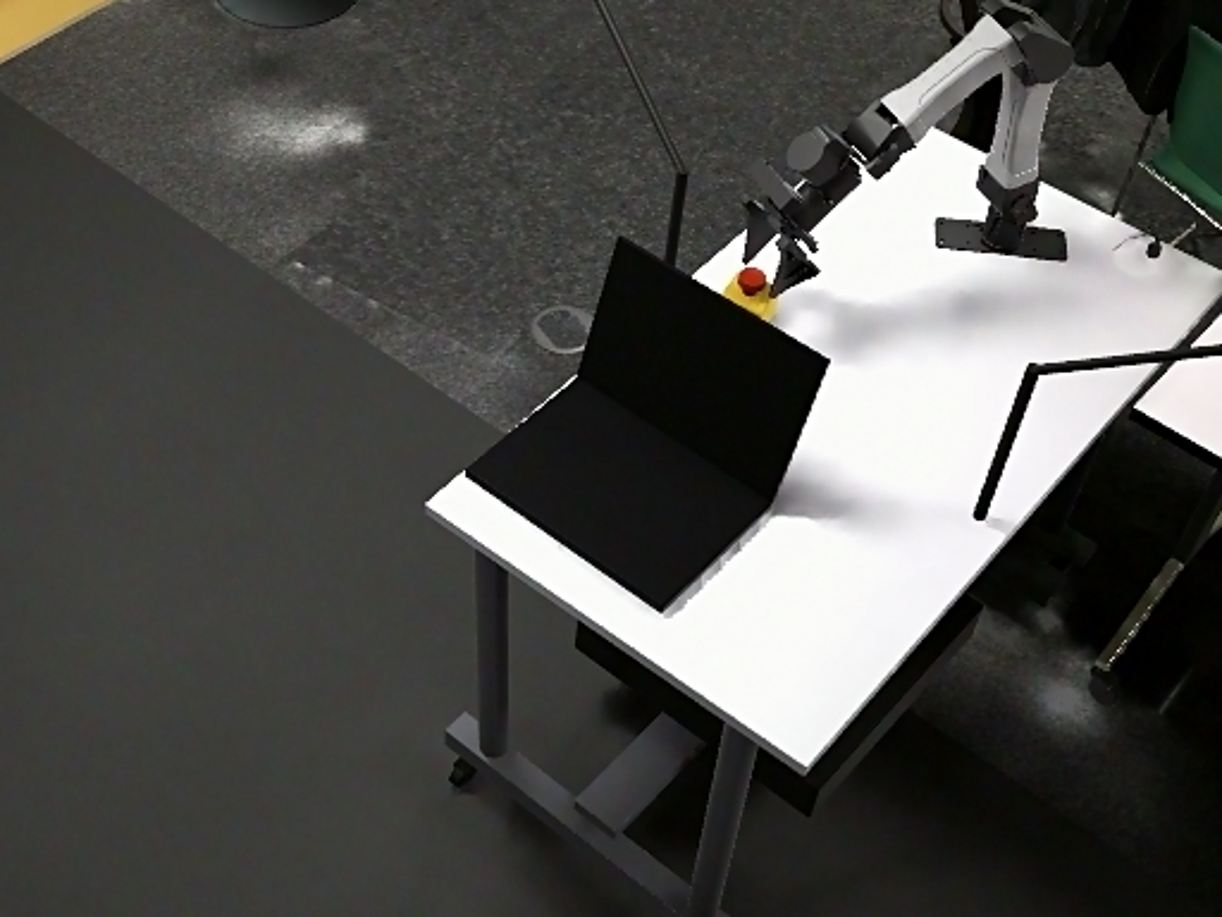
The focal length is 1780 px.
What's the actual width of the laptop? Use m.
0.34m
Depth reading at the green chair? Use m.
3.17m
